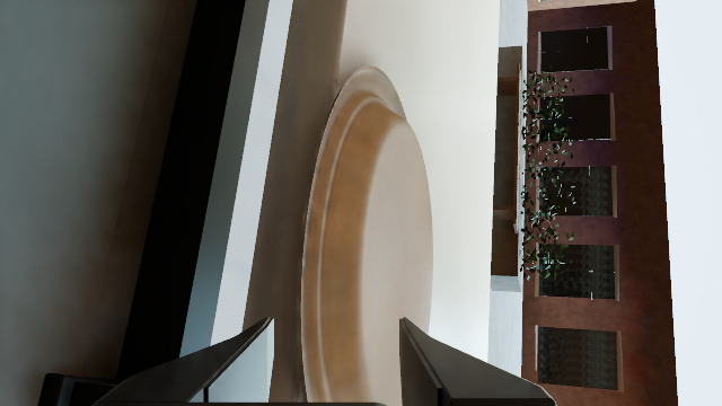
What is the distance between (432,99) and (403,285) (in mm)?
241

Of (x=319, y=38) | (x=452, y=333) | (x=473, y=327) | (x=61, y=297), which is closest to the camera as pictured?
(x=319, y=38)

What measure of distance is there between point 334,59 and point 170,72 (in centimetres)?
120.5

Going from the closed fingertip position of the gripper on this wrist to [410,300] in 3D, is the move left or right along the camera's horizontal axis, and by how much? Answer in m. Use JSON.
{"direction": "right", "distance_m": 0.036}

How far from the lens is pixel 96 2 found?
1.164 meters

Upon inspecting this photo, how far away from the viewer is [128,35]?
1.252 meters

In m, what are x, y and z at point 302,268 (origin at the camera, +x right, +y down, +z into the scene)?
(-0.024, 0.027, 0.245)

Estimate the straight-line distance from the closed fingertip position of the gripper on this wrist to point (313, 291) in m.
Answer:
0.058

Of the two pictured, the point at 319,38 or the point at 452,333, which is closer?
the point at 319,38

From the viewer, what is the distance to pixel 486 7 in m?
0.961

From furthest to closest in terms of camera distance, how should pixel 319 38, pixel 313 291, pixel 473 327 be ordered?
1. pixel 473 327
2. pixel 319 38
3. pixel 313 291

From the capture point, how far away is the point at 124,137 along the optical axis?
4.077 ft

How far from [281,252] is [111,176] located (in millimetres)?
1051

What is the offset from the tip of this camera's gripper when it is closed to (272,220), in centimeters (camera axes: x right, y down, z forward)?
(-3.3, -3.5, 8.2)

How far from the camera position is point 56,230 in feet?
3.520

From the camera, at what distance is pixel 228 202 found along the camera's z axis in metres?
1.372

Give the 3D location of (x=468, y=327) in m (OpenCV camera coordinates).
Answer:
(0.138, 0.160, 0.761)

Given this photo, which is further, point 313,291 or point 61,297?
point 61,297

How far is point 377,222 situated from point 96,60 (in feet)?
3.506

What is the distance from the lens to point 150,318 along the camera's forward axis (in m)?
1.240

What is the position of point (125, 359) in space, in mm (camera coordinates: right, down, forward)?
(-486, 323, 1227)

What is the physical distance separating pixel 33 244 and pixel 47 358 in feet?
0.679

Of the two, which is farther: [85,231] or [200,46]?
[200,46]

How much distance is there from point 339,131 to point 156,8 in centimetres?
122.5

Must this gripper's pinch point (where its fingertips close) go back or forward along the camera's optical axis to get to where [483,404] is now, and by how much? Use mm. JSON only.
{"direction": "back", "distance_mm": 78}

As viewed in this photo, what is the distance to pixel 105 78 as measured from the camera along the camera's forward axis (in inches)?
46.79

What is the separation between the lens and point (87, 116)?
1143 millimetres
